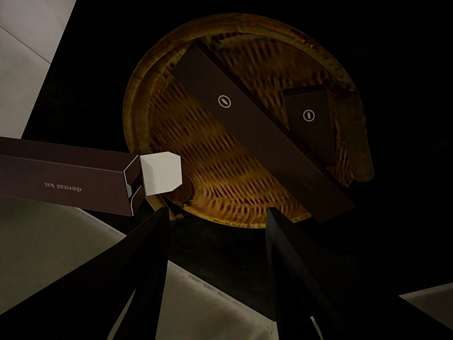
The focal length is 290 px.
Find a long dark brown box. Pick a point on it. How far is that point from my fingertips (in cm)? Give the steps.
Where the fingertips would meet: pixel (218, 218), depth ~ 11.7 cm
Long dark brown box: pixel (78, 187), depth ~ 15.4 cm
Forward = object depth - fingertip depth = 15.4 - 11.7 = 3.7 cm
Right of the fingertips ~ -7.6 cm
Down from the fingertips ~ -1.0 cm
Straight-line distance = sqrt(forward**2 + right**2 + down**2) = sqrt(3.7**2 + (-7.6)**2 + (-1.0)**2) = 8.5 cm
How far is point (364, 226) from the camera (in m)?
0.336
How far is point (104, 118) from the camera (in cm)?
30.2
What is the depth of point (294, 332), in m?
0.090
